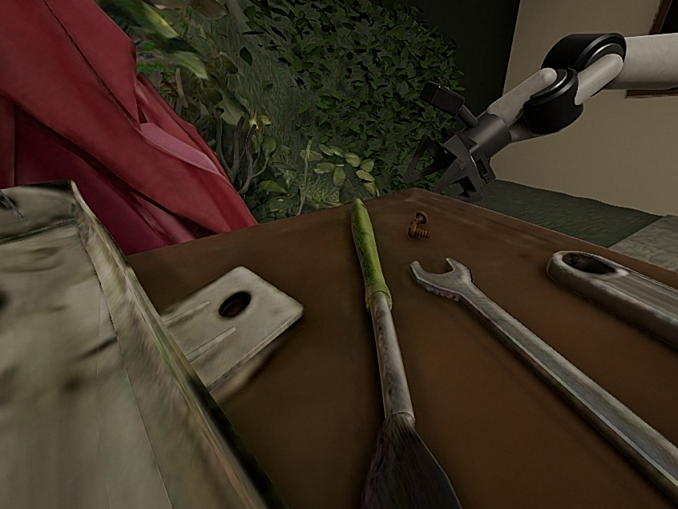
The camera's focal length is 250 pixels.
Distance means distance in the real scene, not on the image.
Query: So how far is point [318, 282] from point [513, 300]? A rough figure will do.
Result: 3 inches.
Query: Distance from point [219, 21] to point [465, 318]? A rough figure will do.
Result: 48 inches.
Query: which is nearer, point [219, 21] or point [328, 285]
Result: Point [328, 285].
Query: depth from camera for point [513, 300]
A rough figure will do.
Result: 3 inches.
